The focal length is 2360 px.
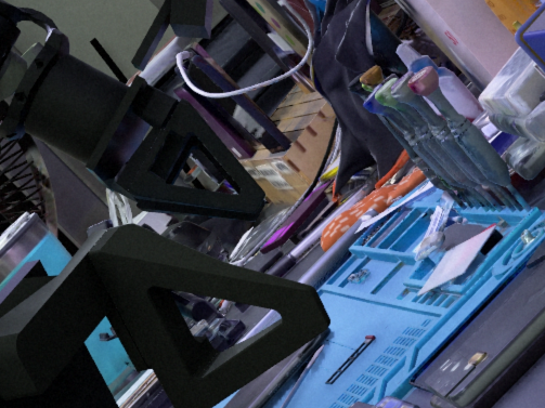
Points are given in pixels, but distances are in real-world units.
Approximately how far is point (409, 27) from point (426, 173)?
1.887 ft

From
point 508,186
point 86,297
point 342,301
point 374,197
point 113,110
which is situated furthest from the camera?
point 374,197

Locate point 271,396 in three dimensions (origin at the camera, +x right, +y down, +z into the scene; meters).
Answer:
(-0.001, 0.128, 1.565)

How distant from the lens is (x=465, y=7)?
1784 mm

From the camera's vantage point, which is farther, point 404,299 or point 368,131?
point 368,131

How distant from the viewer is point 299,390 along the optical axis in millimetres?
1539

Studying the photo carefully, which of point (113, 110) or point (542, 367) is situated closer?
point (542, 367)

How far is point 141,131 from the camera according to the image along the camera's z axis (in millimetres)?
1532

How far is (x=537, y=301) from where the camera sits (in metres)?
1.18

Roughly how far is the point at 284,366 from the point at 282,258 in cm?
38.9

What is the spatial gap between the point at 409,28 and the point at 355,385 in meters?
0.72

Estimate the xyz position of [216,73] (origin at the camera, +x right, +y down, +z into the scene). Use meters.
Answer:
(-0.049, -0.114, 2.065)

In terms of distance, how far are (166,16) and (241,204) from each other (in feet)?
0.42

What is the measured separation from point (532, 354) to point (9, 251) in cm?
94.8

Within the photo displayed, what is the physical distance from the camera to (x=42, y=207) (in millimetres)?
2808

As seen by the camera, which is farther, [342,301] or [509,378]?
[342,301]

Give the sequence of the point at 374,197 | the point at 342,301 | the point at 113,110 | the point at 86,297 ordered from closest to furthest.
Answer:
the point at 86,297, the point at 113,110, the point at 342,301, the point at 374,197

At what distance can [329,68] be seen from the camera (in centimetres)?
188.2

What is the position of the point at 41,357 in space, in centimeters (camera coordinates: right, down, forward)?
(-7.1, 4.7, 72.8)

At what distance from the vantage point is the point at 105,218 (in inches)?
127.78

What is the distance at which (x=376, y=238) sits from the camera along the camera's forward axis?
1710 mm

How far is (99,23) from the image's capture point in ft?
10.63

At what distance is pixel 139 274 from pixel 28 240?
4.274 ft
